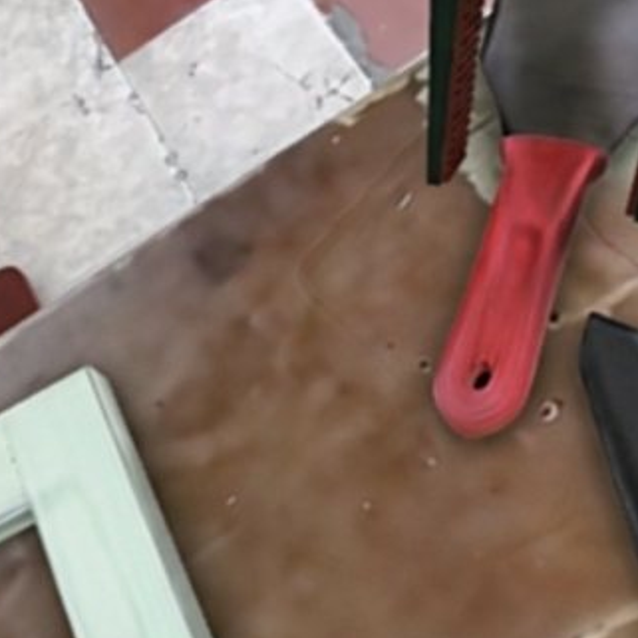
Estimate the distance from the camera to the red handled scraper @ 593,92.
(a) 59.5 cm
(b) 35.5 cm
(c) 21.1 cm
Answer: (b)
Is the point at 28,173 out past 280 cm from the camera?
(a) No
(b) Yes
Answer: (a)
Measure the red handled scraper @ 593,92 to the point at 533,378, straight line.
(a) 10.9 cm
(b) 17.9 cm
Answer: (a)
